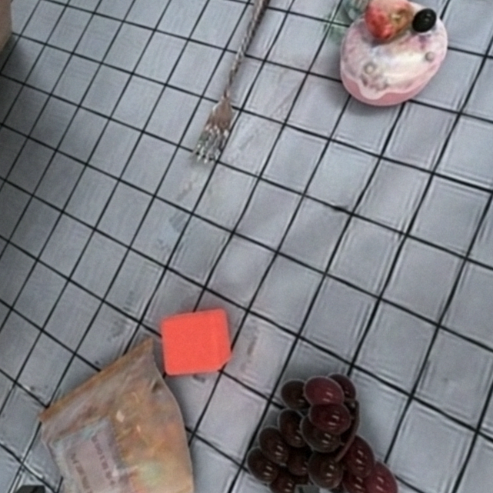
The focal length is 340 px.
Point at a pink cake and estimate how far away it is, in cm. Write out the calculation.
Pixel: (371, 51)
Edge pixels: (353, 22), (428, 80)
Span in pixels = sqrt((428 - 353)^2 + (80 - 22)^2) = 95 px
Physical span: about 6.5 cm
Depth = focal length * physical span / span in pixels = 340 * 6.5 / 95 = 23.3 cm
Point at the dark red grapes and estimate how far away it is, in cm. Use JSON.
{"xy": [330, 408], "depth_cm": 19.3}
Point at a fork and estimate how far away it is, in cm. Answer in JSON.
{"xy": [221, 110], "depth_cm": 28.5}
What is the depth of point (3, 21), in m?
0.29
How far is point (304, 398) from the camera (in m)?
0.21
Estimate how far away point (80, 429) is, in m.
0.21
